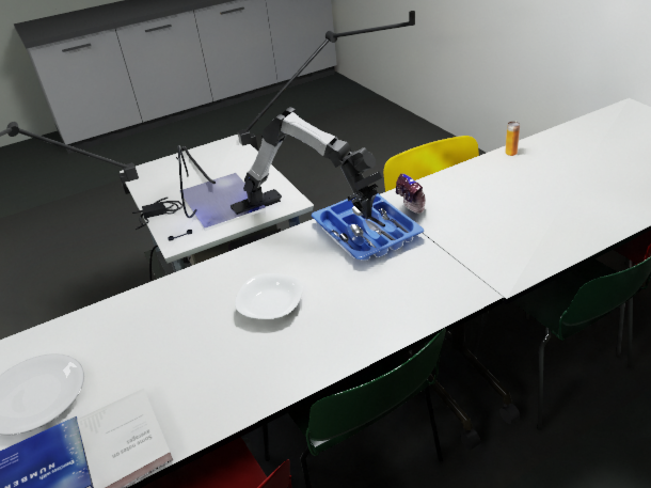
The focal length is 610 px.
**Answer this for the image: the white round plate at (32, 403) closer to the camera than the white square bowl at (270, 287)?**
yes

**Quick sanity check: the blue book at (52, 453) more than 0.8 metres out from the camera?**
yes

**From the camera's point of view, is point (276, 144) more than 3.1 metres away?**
no

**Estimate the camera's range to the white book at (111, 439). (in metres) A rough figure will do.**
The depth is 1.6 metres.

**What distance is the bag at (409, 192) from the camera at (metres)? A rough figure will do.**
It's roughly 2.2 metres from the lens.

